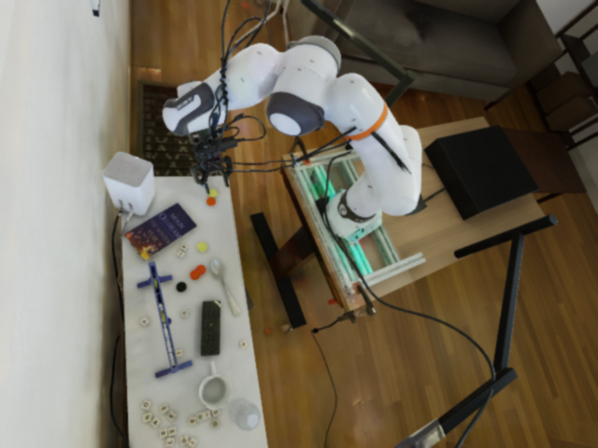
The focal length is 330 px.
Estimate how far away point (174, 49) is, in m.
2.12
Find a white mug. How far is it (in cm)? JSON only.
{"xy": [218, 399], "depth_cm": 95.6}
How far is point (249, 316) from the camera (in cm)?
168.2
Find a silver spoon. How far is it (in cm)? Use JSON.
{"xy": [218, 273], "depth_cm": 109.2}
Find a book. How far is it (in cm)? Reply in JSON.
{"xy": [149, 239], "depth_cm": 103.1}
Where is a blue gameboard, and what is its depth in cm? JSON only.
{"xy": [169, 277], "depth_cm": 102.8}
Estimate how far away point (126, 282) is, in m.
0.99
